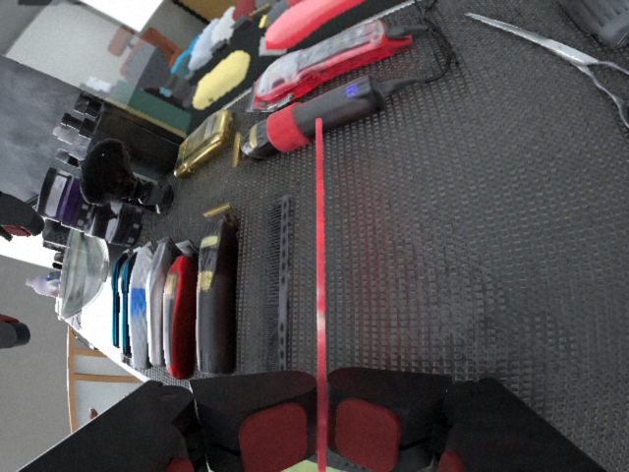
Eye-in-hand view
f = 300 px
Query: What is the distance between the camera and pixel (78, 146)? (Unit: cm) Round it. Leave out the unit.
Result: 38
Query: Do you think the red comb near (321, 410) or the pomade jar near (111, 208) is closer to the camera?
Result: red comb
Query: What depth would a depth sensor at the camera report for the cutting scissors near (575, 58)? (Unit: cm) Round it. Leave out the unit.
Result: 11
